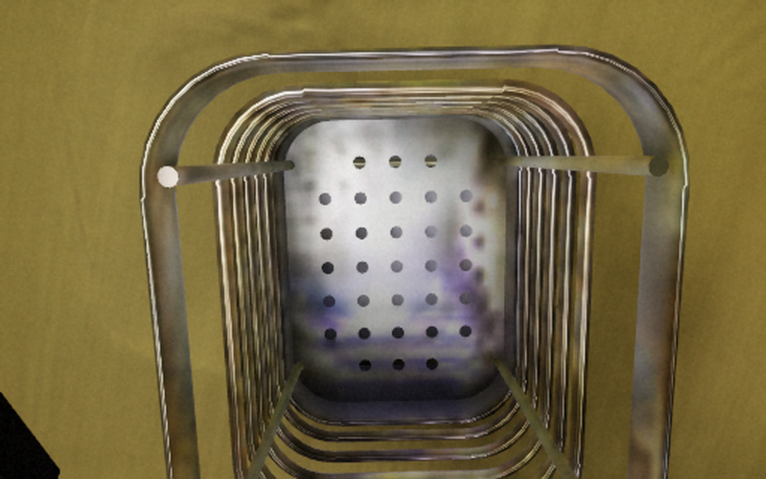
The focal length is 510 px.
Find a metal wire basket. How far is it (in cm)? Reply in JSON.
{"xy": [373, 258], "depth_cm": 16.5}
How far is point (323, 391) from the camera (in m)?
0.173
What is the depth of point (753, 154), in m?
0.173
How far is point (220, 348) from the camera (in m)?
0.184
